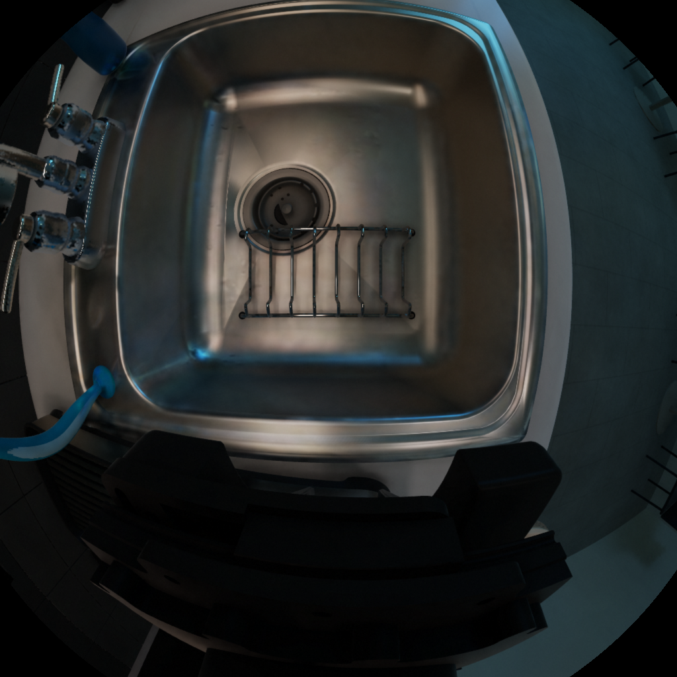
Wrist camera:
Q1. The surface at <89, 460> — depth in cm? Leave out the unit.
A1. 19.0

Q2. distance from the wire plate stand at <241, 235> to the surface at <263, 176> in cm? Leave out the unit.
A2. 8.4

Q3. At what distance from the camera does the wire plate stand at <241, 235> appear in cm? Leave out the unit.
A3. 31.2

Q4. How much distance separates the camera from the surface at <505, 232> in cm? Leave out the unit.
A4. 20.6

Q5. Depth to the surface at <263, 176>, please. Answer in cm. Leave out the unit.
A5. 31.0

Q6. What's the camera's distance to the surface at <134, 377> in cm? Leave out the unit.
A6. 21.2

